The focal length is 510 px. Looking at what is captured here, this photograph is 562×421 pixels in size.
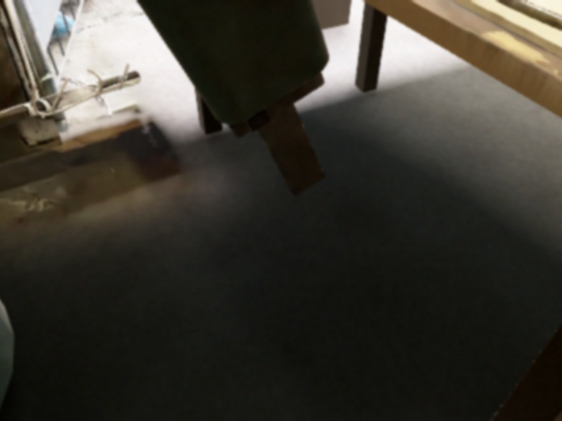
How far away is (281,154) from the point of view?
0.22 meters

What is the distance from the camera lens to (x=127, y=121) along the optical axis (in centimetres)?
127.2

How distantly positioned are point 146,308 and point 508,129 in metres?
0.96

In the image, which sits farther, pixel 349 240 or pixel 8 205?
pixel 8 205

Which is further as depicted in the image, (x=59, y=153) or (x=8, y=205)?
(x=59, y=153)

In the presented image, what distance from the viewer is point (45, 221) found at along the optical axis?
1.03 m

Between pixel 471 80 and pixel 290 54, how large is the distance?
1413 mm

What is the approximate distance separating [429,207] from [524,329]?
31.4cm

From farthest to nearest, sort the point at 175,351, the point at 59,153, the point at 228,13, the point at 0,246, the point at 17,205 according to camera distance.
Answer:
the point at 59,153 > the point at 17,205 > the point at 0,246 > the point at 175,351 > the point at 228,13

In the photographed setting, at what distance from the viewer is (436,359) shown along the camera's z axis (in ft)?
2.67

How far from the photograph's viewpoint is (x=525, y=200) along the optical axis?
3.523 feet

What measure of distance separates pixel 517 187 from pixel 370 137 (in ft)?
1.17

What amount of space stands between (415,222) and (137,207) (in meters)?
0.57

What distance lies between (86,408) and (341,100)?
940 millimetres

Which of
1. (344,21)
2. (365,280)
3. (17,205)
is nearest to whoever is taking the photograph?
(365,280)

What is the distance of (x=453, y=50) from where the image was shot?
41.4cm

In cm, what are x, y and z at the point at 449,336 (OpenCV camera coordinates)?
(28.5, 21.2, 84.3)

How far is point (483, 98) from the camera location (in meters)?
1.35

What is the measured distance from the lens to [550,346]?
443mm

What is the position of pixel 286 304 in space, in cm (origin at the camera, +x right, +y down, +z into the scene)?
(1.0, 16.6, 89.0)

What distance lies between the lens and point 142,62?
1.48m

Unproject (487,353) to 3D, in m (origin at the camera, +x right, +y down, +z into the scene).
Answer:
(0.341, 0.235, 0.820)

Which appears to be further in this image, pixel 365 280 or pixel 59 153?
pixel 59 153
